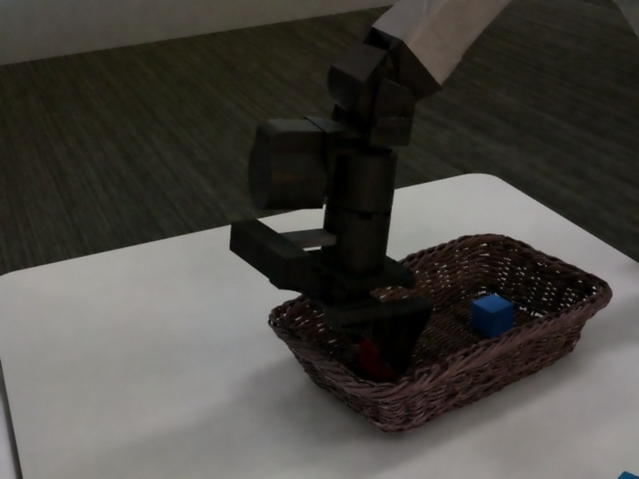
distance camera to point column 442, row 313: 996 mm
estimated depth of the small blue block at pixel column 493, row 310: 927 mm
depth excess of point column 413, row 264 over point column 467, row 439: 171 mm
point column 59, row 435 depth value: 864 mm
depth order point column 432, row 472 vs point column 66, row 282 - farther: point column 66, row 282
point column 227, row 260 depth (from camera): 1165 mm
